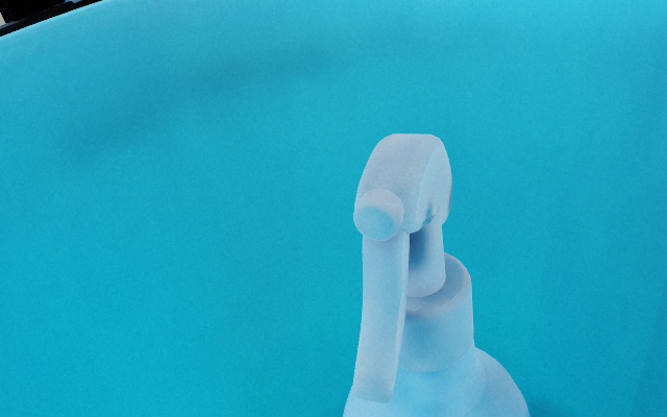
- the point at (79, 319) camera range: 224 mm
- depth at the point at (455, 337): 168 mm
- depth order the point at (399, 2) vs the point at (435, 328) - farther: the point at (399, 2)
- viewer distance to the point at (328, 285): 328 mm
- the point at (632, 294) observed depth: 272 mm
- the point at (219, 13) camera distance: 251 mm
